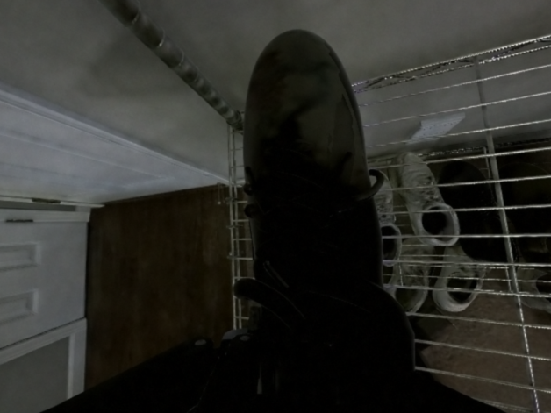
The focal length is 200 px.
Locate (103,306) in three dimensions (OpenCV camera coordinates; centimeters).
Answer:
(-106.7, 61.5, 116.1)

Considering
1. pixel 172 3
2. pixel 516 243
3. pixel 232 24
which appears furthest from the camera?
pixel 516 243

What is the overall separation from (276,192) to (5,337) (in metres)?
1.67

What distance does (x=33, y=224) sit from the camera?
1008 mm

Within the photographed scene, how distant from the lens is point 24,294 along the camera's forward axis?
3.142 feet

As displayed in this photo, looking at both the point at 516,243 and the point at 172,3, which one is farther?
the point at 516,243

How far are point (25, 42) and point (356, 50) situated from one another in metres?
0.39

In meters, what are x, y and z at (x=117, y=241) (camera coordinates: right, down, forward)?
(-0.996, 0.218, 1.173)

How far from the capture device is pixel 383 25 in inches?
9.46

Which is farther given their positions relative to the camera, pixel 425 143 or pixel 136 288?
pixel 136 288

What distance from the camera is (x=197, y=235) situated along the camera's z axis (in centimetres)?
101.8

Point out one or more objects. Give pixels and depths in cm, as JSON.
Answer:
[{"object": "wire shelf rack", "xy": [520, 320], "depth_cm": 22.8}]

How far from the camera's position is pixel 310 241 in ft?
0.27

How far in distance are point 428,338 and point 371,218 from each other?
2.685 ft

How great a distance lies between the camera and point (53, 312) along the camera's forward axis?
1.06 meters

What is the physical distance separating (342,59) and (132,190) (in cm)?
104.3

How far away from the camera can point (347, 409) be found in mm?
80

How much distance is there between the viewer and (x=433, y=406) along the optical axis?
5.9cm
